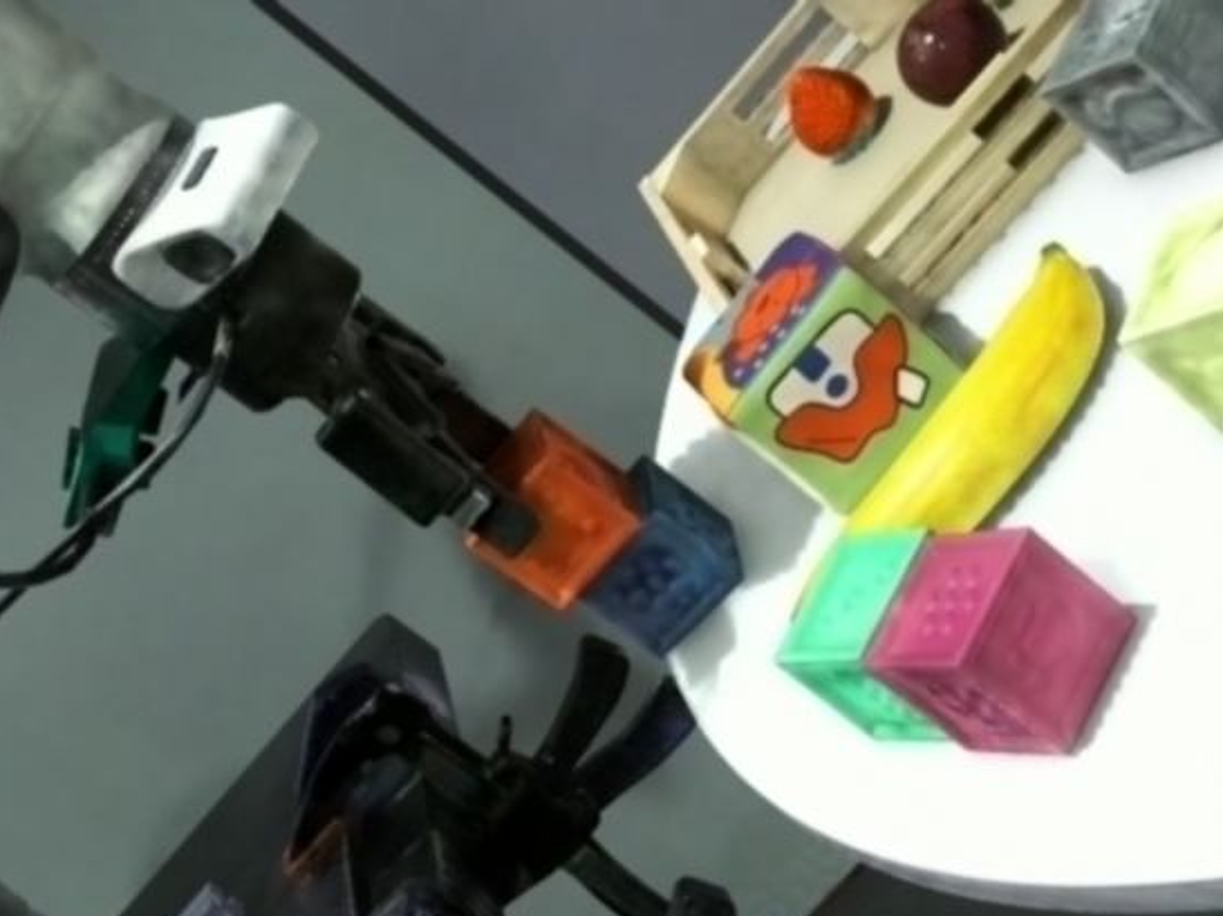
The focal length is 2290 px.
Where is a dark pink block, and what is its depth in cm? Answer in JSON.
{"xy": [973, 655], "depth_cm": 71.7}
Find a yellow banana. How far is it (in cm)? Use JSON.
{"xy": [935, 480], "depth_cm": 84.3}
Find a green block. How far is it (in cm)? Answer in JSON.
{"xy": [829, 673], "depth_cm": 80.1}
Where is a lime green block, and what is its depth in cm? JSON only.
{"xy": [1210, 298], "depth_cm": 72.1}
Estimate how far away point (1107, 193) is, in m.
0.927
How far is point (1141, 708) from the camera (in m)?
0.717
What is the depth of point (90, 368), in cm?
190.4
